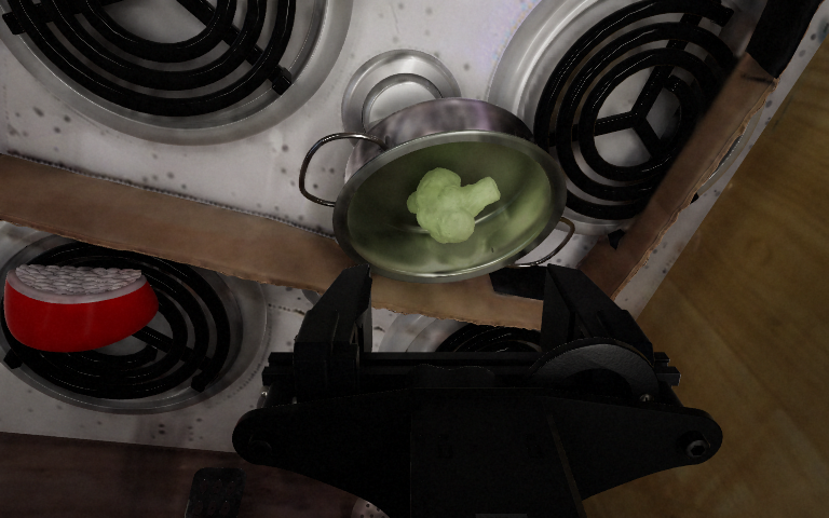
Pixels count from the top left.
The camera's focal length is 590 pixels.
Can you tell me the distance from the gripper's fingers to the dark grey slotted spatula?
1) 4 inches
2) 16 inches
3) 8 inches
3
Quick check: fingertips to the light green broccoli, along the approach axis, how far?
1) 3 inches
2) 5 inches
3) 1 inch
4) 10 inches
1
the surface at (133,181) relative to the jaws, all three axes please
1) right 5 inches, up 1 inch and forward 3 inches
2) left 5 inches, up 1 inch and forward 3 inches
2
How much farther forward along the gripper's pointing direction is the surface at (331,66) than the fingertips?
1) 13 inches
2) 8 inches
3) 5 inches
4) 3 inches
4
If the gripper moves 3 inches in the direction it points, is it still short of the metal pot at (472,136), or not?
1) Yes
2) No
2
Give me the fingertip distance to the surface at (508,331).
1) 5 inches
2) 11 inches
1
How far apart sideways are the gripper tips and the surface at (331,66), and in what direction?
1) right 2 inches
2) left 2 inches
2
